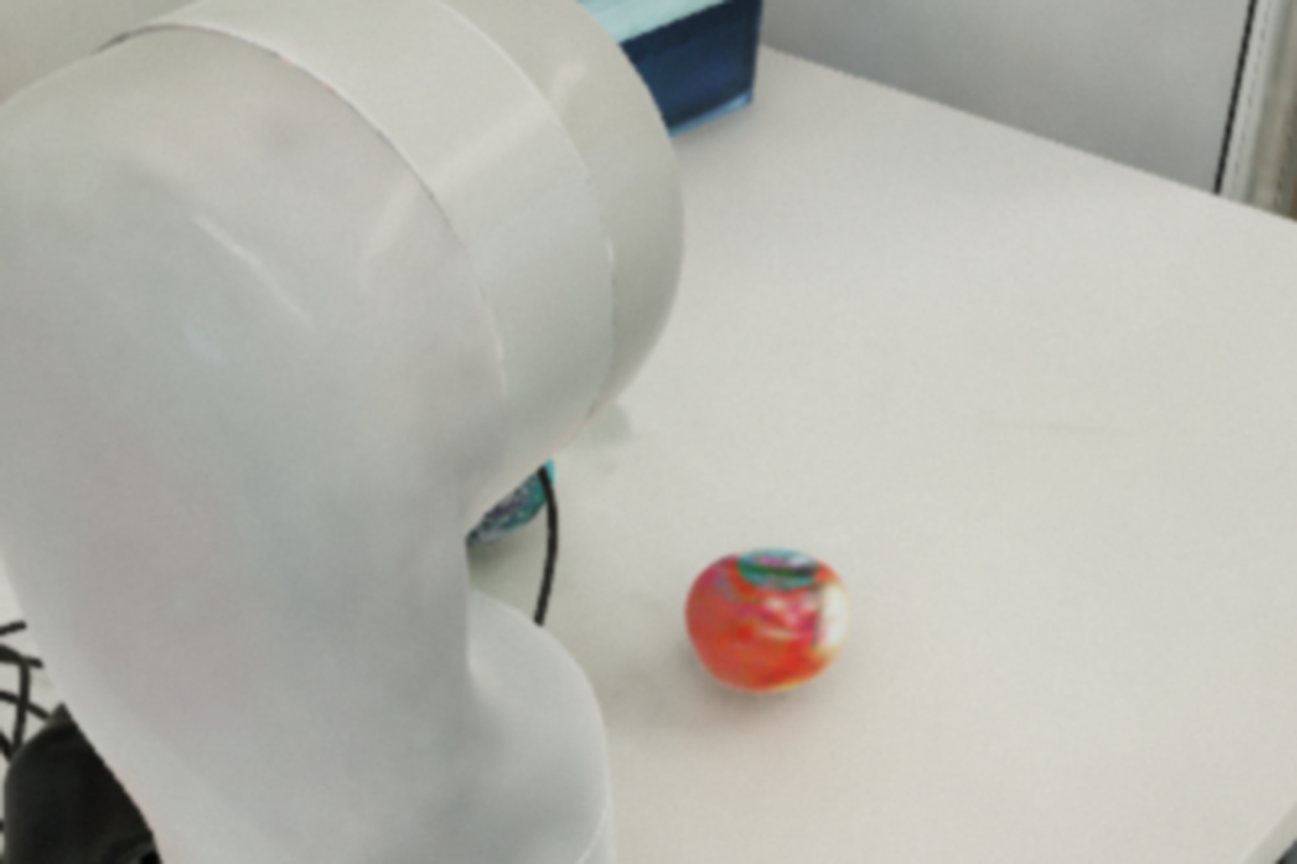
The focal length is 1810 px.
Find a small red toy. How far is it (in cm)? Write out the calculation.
Position in the image: (806, 614)
Edges: (684, 621), (850, 621)
Apparent size = 850 - 684 = 166 px
Actual size ≈ 6.1 cm
Distance from the camera = focal length · actual size / apparent size = 1810 · 6.1 / 166 = 66.5 cm
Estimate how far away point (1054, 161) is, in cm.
104.5
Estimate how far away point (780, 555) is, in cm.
67.6
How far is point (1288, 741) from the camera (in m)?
0.668
